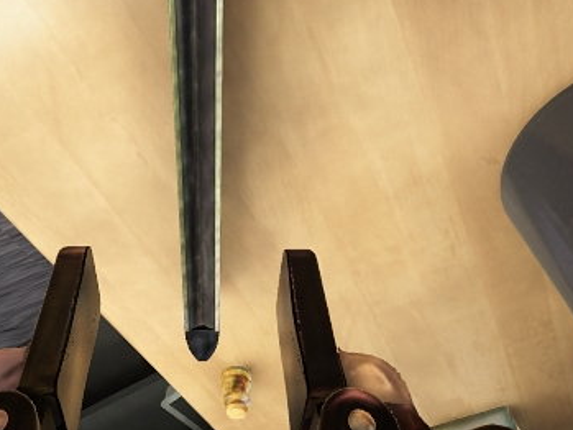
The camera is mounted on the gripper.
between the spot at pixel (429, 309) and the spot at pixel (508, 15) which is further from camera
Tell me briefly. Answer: The spot at pixel (429, 309), I'd say.
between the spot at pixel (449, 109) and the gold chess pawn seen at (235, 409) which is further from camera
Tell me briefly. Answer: The gold chess pawn seen at (235, 409), I'd say.
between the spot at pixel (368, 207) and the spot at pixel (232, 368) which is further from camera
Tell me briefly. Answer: The spot at pixel (232, 368), I'd say.
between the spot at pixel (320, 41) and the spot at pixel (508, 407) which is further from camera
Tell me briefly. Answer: The spot at pixel (508, 407), I'd say.
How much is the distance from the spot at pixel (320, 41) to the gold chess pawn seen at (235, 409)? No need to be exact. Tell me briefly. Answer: 0.20 meters
